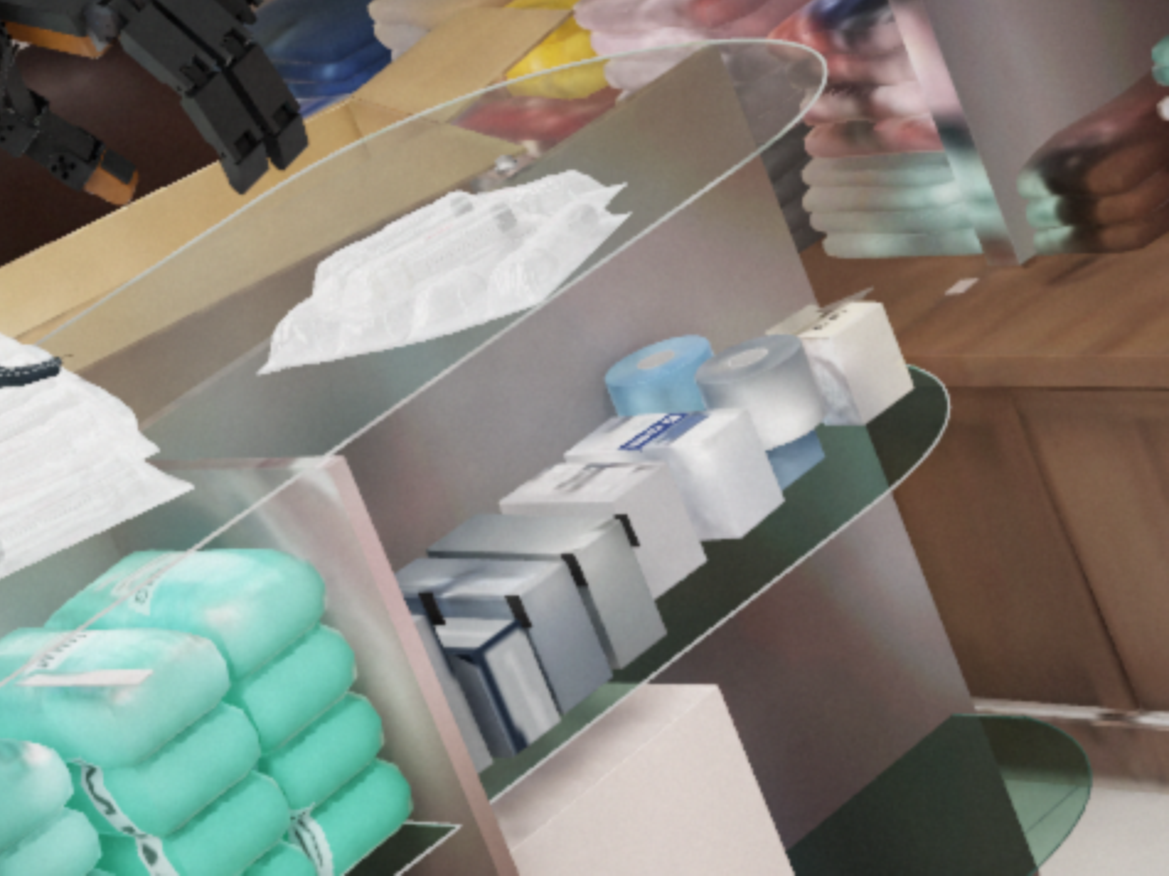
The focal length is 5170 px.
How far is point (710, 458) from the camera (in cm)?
330.3
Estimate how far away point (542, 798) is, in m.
3.181
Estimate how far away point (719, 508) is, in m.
3.317
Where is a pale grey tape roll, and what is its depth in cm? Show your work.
Pixel: (769, 394)
Edge pixels: (721, 408), (814, 374)
Apparent span = sqrt((814 - 721)^2 + (408 - 374)^2) = 99 px
Real span ≈ 6.6 cm
Distance = focal length * real span / apparent span = 5170 * 6.6 / 99 = 344.7 cm
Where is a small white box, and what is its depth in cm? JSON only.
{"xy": [842, 362], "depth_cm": 341.2}
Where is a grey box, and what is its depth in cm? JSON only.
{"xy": [552, 641], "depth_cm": 314.9}
